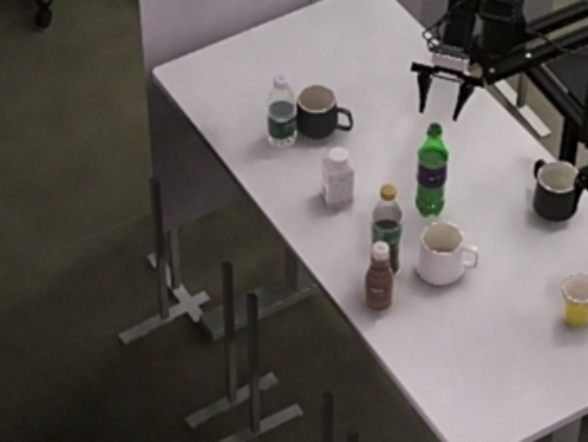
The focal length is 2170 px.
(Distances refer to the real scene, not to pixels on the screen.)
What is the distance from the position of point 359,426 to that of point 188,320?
1.669ft

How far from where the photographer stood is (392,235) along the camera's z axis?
412.7cm

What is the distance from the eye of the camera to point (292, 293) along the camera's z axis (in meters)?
5.21

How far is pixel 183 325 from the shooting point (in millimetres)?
5182

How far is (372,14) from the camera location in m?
4.74

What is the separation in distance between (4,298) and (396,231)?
4.707ft

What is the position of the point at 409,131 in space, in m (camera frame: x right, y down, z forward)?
(0.240, -0.186, 4.505)

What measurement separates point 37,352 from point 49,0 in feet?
3.67

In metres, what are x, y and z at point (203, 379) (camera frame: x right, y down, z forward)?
(-0.211, 0.370, 5.077)

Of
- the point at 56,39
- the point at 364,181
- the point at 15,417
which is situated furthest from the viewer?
the point at 56,39

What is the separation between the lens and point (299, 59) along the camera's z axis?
4.64 m

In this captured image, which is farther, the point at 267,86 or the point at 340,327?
the point at 340,327

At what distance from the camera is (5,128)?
561.0 cm

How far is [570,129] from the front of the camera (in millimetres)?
4949

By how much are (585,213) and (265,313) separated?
1.09 meters

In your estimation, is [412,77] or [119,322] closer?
[412,77]

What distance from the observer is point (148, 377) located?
5081mm

